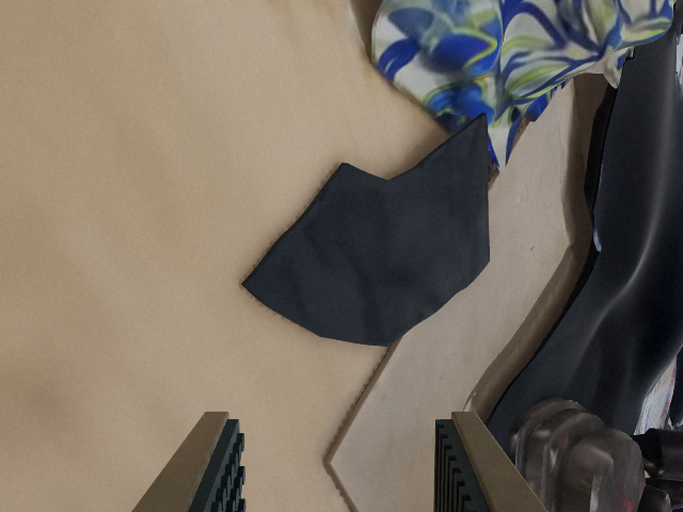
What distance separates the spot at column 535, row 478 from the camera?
The spot at column 535, row 478 sits about 16.2 inches away.
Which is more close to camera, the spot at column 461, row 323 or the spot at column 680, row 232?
The spot at column 461, row 323, I think.
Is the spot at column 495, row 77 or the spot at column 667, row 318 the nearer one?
Going with the spot at column 495, row 77.
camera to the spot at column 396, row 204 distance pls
Somewhere near 11.1 inches.
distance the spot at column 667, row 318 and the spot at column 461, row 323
I'd say 14.7 inches.
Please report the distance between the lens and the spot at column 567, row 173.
18.0 inches, roughly.
